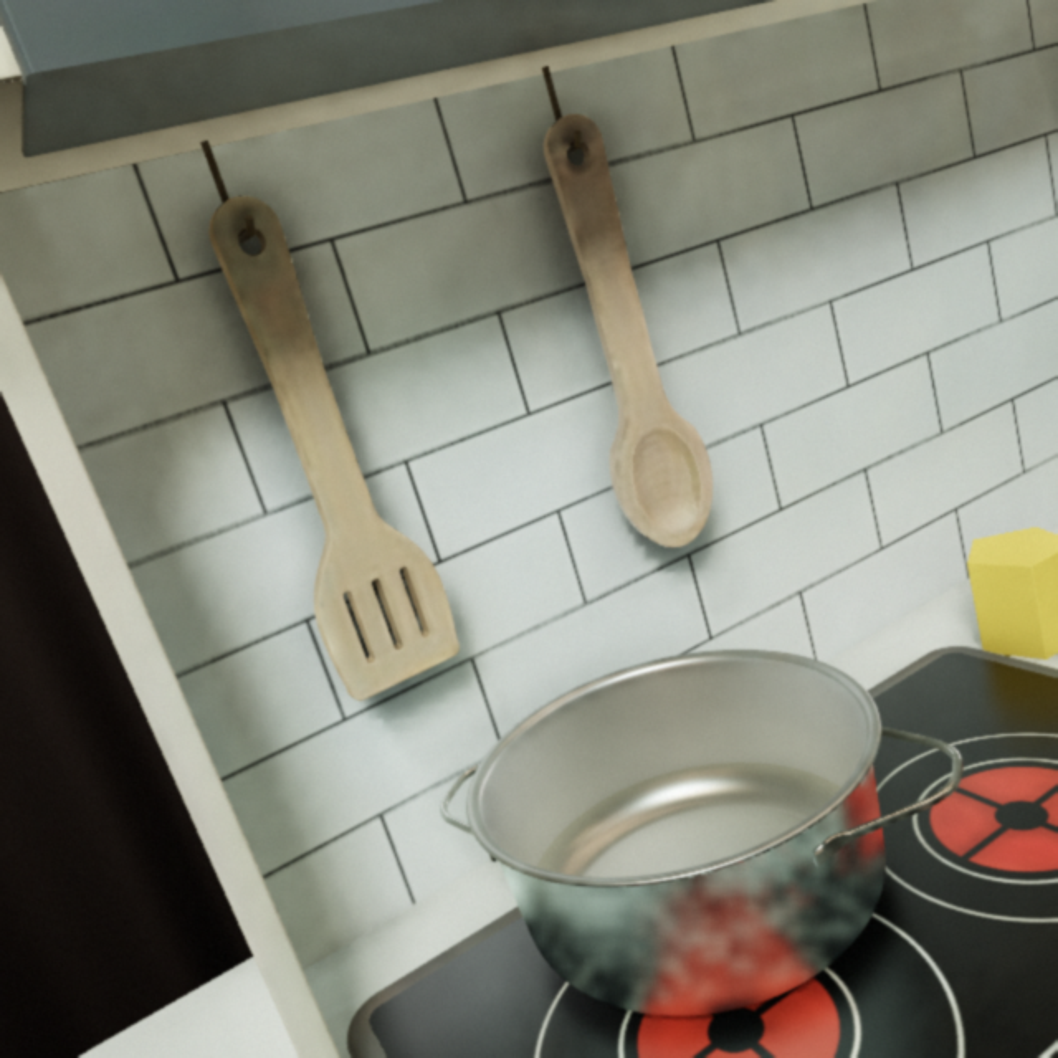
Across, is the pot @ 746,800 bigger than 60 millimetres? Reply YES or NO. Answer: YES
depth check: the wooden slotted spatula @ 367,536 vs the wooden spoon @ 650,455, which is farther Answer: the wooden spoon
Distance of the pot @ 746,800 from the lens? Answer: 335 millimetres
